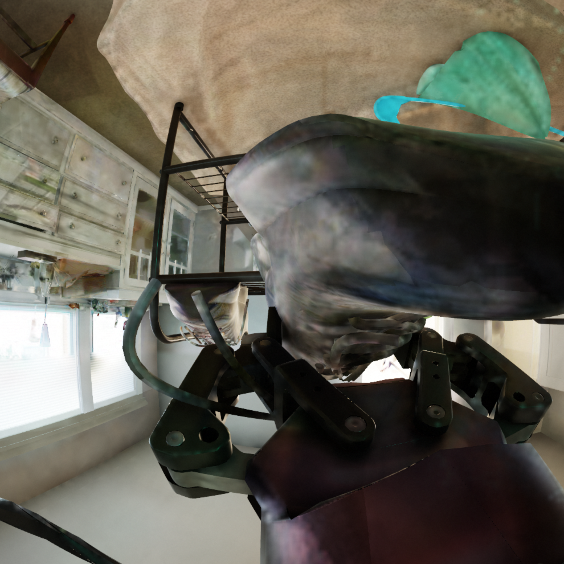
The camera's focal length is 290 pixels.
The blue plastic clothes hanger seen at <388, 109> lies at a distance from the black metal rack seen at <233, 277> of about thirty-three centimetres.
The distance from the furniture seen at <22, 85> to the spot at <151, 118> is sixty-eight centimetres.
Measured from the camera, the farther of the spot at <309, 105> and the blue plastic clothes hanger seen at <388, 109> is the spot at <309, 105>.
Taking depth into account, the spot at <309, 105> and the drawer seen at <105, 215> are one hundred seventy-four centimetres apart.
